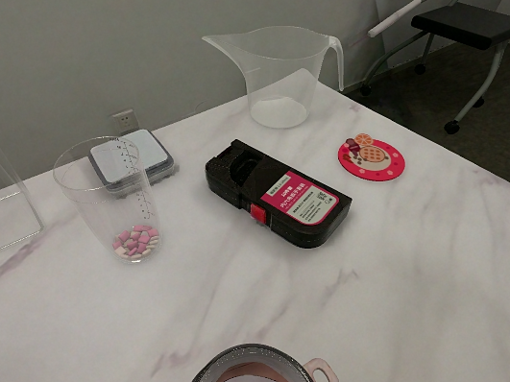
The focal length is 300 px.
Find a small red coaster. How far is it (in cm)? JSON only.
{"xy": [372, 165], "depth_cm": 52.9}
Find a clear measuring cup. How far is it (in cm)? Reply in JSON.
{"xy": [111, 206], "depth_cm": 31.0}
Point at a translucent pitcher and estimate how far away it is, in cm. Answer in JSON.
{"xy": [277, 66], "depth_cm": 50.7}
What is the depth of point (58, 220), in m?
0.460
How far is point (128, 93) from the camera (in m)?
1.234
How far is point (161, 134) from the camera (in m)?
0.601
